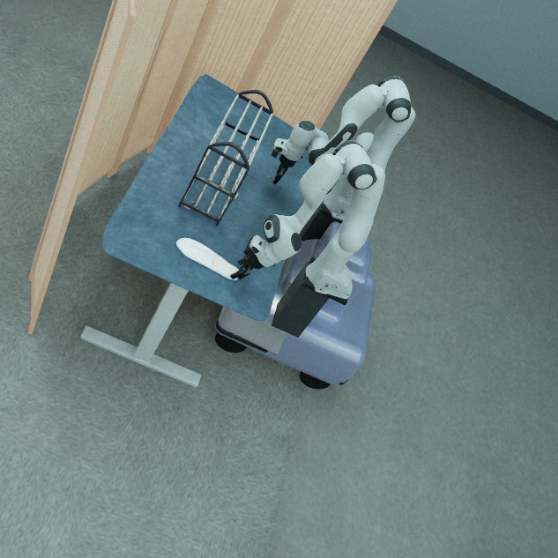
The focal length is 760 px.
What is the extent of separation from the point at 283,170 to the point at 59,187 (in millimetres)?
969

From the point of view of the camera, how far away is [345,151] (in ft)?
9.236

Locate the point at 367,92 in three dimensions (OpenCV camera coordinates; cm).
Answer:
(36.3, -77.0, 312.5)

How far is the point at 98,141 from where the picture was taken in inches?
147.72

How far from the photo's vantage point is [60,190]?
319.0 centimetres

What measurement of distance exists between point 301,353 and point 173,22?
5.535 ft

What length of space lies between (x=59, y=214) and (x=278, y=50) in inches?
62.62

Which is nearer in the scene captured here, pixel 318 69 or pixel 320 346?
pixel 320 346

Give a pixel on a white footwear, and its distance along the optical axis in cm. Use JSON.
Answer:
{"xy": [219, 263], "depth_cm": 311.3}

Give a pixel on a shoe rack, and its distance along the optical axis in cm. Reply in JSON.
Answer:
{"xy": [241, 164], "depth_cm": 299.2}

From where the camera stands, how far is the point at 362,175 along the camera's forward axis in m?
2.741

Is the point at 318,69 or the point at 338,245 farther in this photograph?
the point at 318,69

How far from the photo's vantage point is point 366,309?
3.837 m

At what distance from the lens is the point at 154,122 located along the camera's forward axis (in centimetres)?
426.2

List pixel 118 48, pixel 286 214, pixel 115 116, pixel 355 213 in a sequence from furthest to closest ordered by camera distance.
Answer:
pixel 115 116 → pixel 286 214 → pixel 355 213 → pixel 118 48

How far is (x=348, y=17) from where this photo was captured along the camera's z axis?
3.870 metres

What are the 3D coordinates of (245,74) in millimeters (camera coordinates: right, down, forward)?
(-183, -1117, 4158)

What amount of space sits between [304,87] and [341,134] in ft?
3.652

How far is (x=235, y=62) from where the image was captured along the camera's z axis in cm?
409.4
